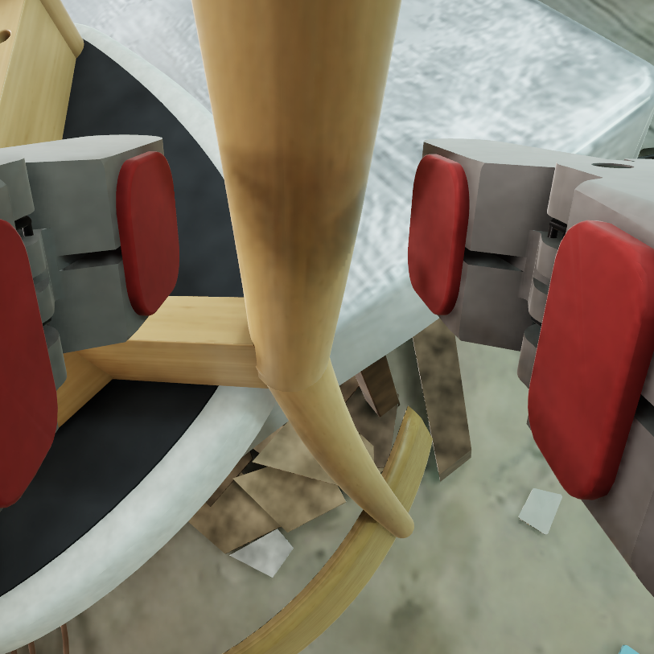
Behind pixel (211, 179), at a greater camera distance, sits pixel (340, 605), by 18.5 cm.
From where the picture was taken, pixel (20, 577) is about 28.9 cm away.
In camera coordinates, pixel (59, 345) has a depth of 9.5 cm.
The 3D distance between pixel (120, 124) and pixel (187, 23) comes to 20.2 cm.
